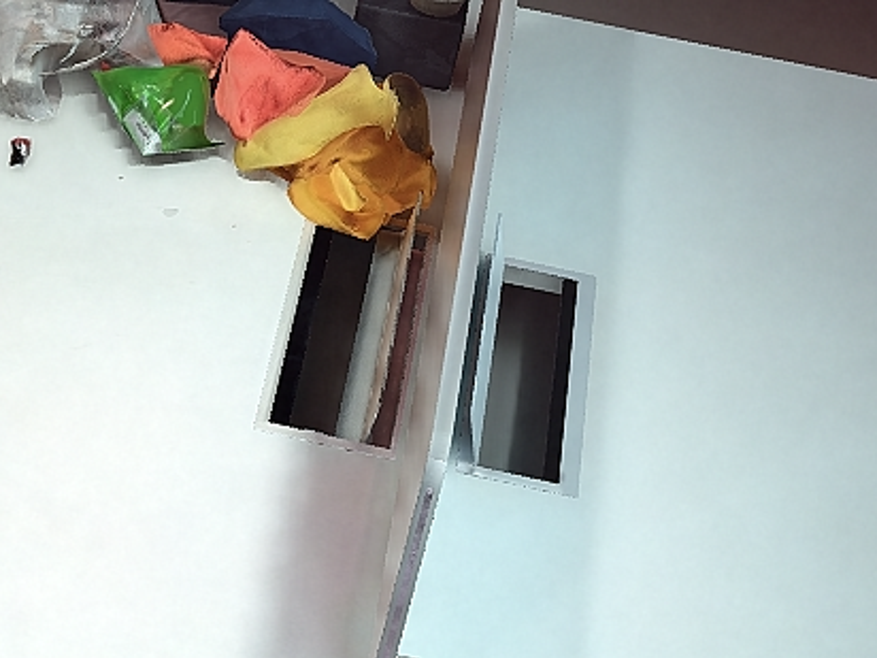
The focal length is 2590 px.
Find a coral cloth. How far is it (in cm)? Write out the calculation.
Position in the image: (247, 99)
Opposite edges: (224, 119), (254, 36)
Size in pixels = sqrt((254 - 224)^2 + (119 - 36)^2) = 88 px
True size ≈ 9.5 cm
Depth = focal length * true size / size in pixels = 2590 * 9.5 / 88 = 279.6 cm
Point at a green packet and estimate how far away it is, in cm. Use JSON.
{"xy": [175, 111], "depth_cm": 278.8}
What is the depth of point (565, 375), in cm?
261.6
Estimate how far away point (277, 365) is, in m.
2.57
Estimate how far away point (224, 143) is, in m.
2.83
